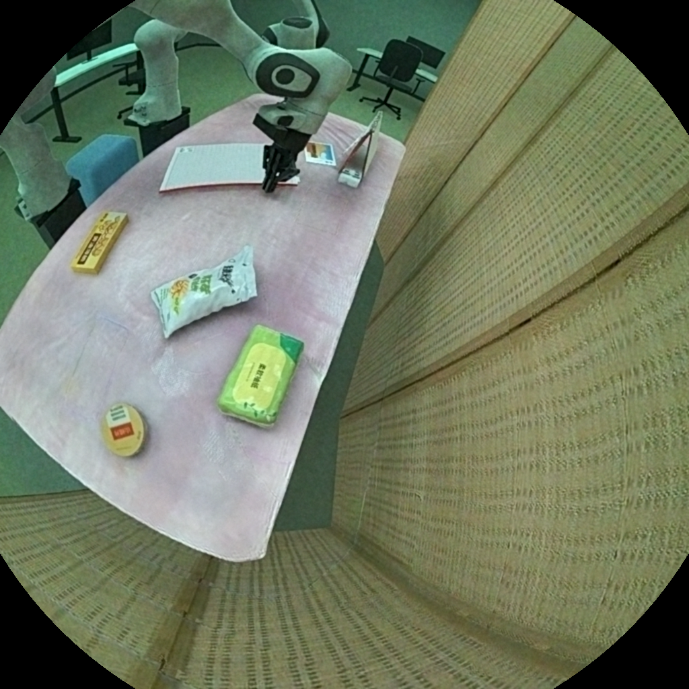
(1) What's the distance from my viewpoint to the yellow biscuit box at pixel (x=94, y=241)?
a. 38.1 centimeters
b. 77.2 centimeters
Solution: a
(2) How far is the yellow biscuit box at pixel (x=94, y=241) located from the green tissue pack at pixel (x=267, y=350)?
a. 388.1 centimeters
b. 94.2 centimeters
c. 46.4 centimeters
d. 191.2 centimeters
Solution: c
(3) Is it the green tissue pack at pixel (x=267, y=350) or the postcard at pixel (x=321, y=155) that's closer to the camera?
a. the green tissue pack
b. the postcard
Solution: a
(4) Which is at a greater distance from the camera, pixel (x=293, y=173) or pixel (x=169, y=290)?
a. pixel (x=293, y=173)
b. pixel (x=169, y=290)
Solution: a
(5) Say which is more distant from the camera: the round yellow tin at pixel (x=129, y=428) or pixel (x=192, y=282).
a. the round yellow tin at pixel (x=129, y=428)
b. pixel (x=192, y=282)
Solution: b
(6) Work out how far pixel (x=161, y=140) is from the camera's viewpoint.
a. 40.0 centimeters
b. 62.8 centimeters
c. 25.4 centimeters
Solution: b
